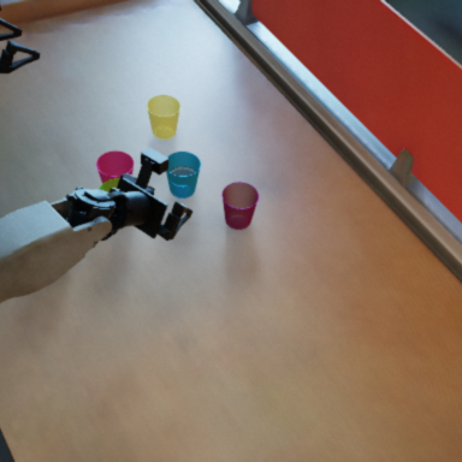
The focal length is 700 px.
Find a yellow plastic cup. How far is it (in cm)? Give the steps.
Pixel: (166, 104)
Edge pixels: (163, 95), (163, 139)
Span in the image = 139 - 95 = 44 px
Physical span ≈ 10.2 cm
Distance = focal length * physical span / span in the image = 700 * 10.2 / 44 = 162.3 cm
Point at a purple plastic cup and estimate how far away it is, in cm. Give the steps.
Pixel: (238, 202)
Edge pixels: (240, 181), (240, 229)
Span in the image = 229 - 181 = 48 px
Physical span ≈ 10.2 cm
Distance = focal length * physical span / span in the image = 700 * 10.2 / 48 = 148.7 cm
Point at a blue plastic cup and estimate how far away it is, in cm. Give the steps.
Pixel: (185, 161)
Edge pixels: (181, 198), (184, 151)
Span in the image = sqrt((184 - 181)^2 + (198 - 151)^2) = 47 px
Physical span ≈ 10.2 cm
Distance = focal length * physical span / span in the image = 700 * 10.2 / 47 = 151.9 cm
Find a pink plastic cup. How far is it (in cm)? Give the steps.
Pixel: (106, 167)
Edge pixels: (97, 170), (133, 159)
Span in the image = sqrt((133 - 97)^2 + (170 - 159)^2) = 38 px
Physical span ≈ 7.8 cm
Distance = focal length * physical span / span in the image = 700 * 7.8 / 38 = 143.7 cm
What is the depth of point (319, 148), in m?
1.72
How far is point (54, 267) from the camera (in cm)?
104.8
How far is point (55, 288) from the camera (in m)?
1.36
